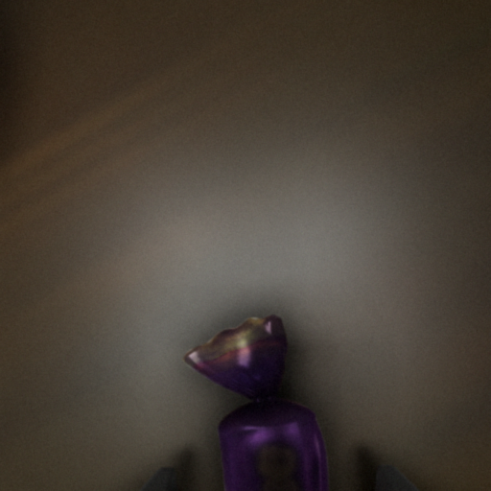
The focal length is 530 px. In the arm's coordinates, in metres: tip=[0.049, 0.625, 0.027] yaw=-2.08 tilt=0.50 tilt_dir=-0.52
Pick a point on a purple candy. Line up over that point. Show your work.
Purple candy: at (269, 432)
Where the gripper would land: (274, 476)
Error right in the image ≈ 0.000 m
Error up in the image ≈ 0.009 m
Image right, in the arm's axes = (cos(yaw), sin(yaw)) = (cos(-2.08), sin(-2.08)) = (-0.487, -0.873)
Image up, in the arm's axes = (-sin(yaw), cos(yaw)) = (0.873, -0.487)
Move = error right × image right + error up × image up = 0.000 × (-0.487, -0.873) + 0.009 × (0.873, -0.487) = (0.008, -0.004) m
Target = tip + move = (0.049, 0.625) + (0.008, -0.004) = (0.057, 0.621) m
Distance to move = √(0.008² + (-0.004)²) = 0.009 m
Lined up already (within 0.02 m)? 0.009 < 0.02, so yes
